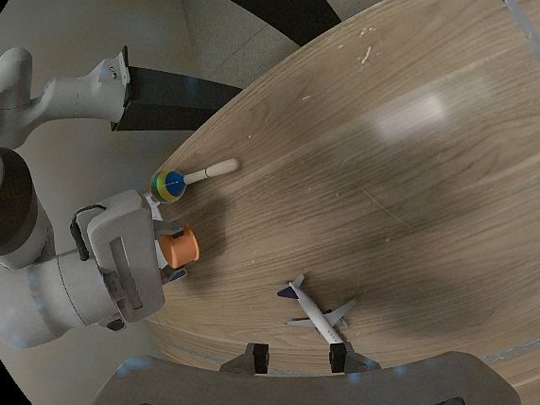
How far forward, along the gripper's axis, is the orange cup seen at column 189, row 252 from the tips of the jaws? 5.2 inches
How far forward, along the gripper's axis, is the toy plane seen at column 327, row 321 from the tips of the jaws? 5.1 inches
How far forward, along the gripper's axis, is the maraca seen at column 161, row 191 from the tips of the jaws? 7.4 inches
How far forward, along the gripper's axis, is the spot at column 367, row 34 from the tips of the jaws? 1.7 inches
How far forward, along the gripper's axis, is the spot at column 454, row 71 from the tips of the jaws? 0.4 inches
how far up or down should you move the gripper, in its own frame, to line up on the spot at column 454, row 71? up by 9.1 inches
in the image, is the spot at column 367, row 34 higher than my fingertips yes
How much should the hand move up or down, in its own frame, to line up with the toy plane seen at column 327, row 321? down by 1.8 inches
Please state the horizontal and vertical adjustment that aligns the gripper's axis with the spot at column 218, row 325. left by 6.3 inches / down by 6.1 inches
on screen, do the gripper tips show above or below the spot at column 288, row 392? above
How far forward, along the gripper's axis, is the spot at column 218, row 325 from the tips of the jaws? 11.3 inches
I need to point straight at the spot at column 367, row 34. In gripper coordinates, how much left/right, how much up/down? right by 2.9 inches / up by 11.2 inches
